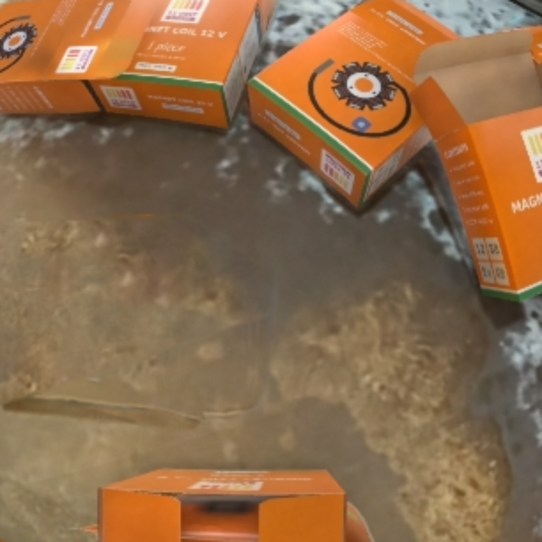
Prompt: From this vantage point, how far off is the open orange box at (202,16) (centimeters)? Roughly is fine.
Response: 34 cm

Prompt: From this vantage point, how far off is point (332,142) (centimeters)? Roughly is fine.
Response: 29 cm

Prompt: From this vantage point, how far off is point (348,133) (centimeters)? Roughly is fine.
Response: 30 cm

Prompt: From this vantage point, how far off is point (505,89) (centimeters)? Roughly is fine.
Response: 30 cm

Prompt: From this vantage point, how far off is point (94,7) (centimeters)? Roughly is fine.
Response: 35 cm

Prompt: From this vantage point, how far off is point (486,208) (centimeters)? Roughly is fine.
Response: 27 cm

